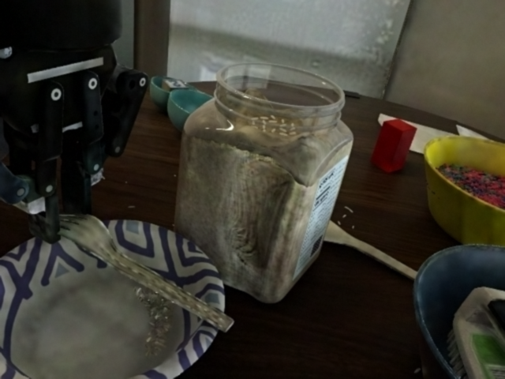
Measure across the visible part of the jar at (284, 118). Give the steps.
Actual size ≈ 9.4 cm
Opposite edges: (216, 88), (344, 145)
Apparent size = sqrt((344 - 216)^2 + (145 - 88)^2) = 140 px
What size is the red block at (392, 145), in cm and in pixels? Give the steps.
Actual size ≈ 6.3 cm
Opposite edges: (383, 169), (402, 120)
Apparent size = sqrt((402 - 383)^2 + (169 - 120)^2) = 53 px
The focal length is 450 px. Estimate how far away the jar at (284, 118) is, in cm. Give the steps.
Depth = focal length * actual size / apparent size = 450 * 9.4 / 140 = 30.2 cm
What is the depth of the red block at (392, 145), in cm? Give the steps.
Depth = focal length * actual size / apparent size = 450 * 6.3 / 53 = 53.5 cm
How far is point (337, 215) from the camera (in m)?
0.46
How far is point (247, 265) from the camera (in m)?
0.32
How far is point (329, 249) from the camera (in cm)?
40.5
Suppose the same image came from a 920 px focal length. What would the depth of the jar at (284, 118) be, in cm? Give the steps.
Depth = focal length * actual size / apparent size = 920 * 9.4 / 140 = 61.8 cm
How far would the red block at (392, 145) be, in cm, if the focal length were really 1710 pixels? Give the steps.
Depth = focal length * actual size / apparent size = 1710 * 6.3 / 53 = 203.3 cm
